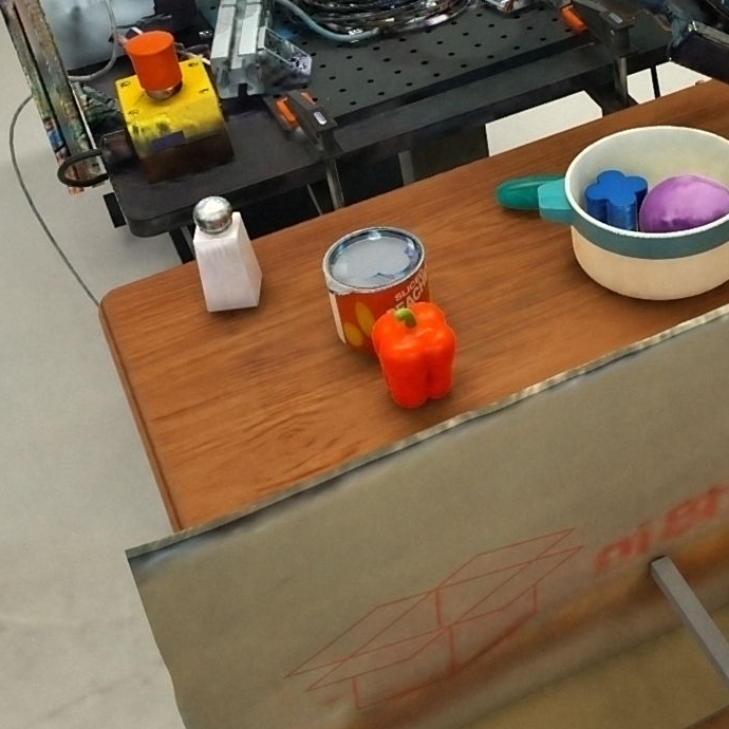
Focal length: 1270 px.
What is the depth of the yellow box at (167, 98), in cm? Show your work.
Real span ≈ 11.3 cm
Endpoints: (144, 33), (192, 170)
Span in the image = sqrt((192 - 144)^2 + (170 - 33)^2) = 145 px
Depth = focal length * real span / span in the image = 1270 * 11.3 / 145 = 99.0 cm
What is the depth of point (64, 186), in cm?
239.2
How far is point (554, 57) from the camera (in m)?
1.103
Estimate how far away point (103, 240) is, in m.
2.239
